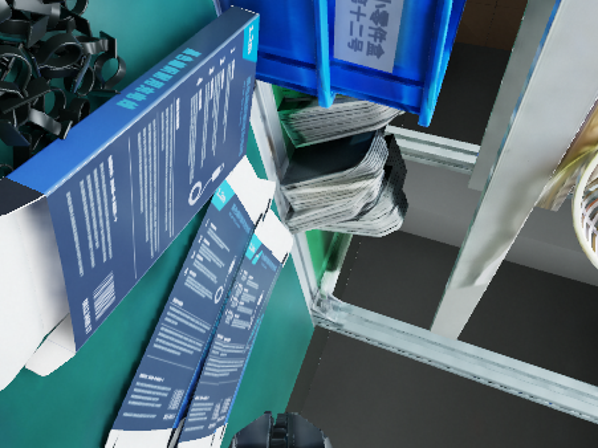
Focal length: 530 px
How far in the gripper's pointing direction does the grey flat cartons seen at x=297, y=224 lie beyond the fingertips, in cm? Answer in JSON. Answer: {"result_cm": 37.1}
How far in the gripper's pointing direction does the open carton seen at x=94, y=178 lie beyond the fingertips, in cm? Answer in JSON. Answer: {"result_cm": 5.8}
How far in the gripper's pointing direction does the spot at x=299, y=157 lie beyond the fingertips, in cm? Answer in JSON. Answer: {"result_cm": 36.4}
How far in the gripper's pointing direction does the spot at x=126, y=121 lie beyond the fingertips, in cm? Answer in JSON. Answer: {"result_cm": 7.3}
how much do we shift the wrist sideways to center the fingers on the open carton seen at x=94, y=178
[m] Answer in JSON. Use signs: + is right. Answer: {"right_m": -0.064}
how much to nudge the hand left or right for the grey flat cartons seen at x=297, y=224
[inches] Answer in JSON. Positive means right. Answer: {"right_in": 0.7}
